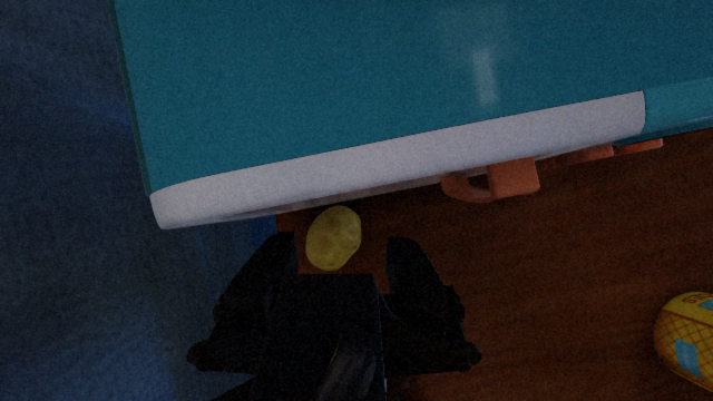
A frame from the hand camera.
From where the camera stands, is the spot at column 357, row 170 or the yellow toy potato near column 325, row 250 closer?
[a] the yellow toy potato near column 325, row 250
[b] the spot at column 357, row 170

[b] the spot at column 357, row 170

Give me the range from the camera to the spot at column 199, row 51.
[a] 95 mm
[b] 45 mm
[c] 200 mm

[a] 95 mm

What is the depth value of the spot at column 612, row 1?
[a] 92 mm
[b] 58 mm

[a] 92 mm

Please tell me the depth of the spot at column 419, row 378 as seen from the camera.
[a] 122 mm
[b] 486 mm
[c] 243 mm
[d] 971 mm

[c] 243 mm

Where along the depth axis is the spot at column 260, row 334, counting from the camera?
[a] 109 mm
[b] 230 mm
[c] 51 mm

[a] 109 mm

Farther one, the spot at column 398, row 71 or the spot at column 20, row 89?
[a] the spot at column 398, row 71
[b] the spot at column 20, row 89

[b] the spot at column 20, row 89

